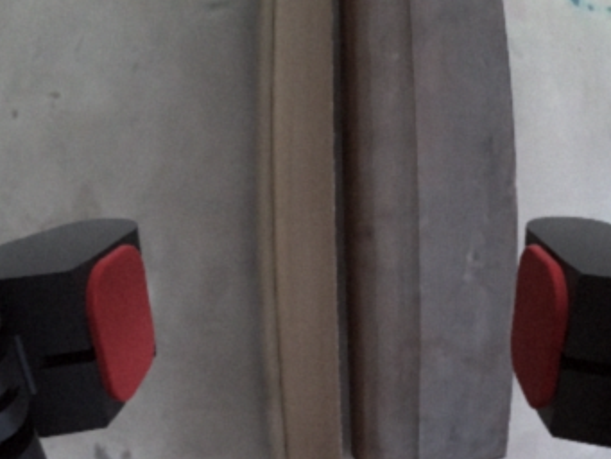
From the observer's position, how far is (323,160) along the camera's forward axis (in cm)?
18.5

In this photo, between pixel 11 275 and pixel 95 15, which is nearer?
pixel 11 275

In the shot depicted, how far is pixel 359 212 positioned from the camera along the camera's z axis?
261 mm

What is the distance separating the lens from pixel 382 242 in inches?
9.91

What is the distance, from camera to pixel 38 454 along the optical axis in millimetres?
76

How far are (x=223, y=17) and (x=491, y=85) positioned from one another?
0.567 ft

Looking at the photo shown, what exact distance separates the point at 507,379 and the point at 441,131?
163 mm

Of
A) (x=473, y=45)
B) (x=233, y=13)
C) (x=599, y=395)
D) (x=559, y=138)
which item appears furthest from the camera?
(x=559, y=138)

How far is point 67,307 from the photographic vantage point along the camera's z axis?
8.4cm

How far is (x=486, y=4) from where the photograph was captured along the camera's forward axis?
245mm

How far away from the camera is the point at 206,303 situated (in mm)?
278

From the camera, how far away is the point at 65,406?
8.7cm

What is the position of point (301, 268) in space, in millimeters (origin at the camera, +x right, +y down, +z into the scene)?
(-2, 16, 187)

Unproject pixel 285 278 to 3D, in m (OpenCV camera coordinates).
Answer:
(-0.008, 0.020, 0.186)

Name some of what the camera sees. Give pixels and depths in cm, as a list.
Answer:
- brown plank [287,86]: 18.0 cm

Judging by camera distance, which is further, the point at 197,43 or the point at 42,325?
the point at 197,43

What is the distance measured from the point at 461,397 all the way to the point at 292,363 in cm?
13.1

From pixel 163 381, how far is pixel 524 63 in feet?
1.12
